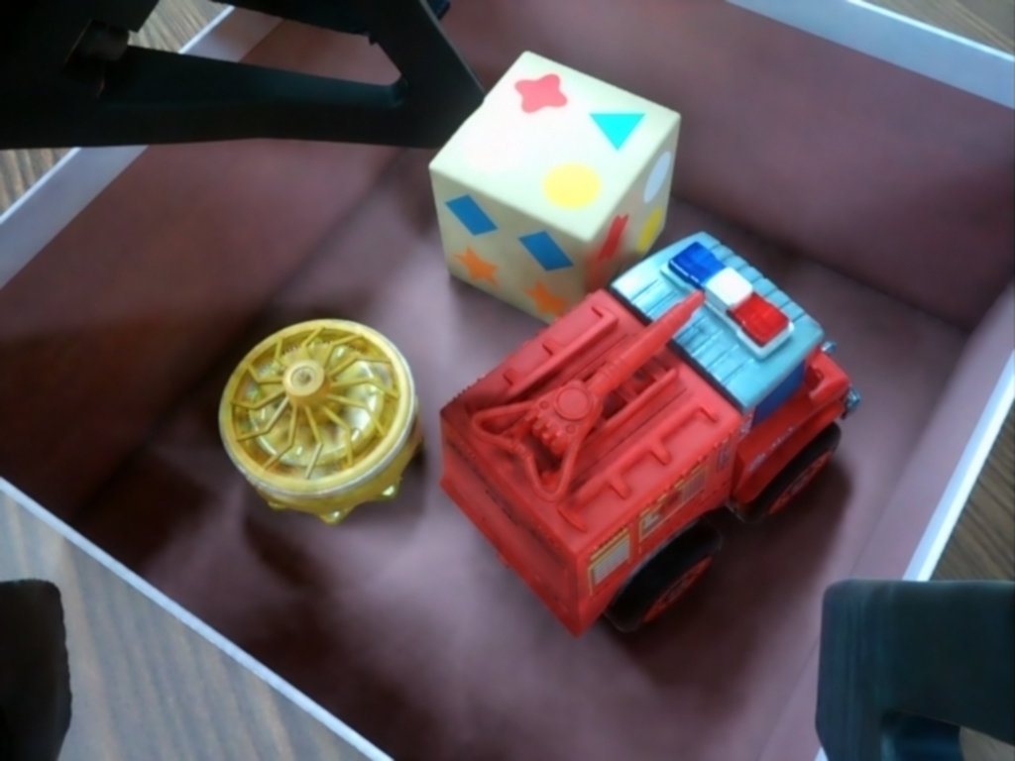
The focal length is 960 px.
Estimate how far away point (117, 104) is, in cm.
14.0
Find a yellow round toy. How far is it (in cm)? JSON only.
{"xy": [345, 434], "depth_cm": 24.3}
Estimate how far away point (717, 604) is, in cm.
24.2
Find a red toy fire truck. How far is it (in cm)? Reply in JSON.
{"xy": [598, 462], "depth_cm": 19.0}
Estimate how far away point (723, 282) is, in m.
0.202
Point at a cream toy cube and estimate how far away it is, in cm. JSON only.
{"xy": [593, 162], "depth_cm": 25.0}
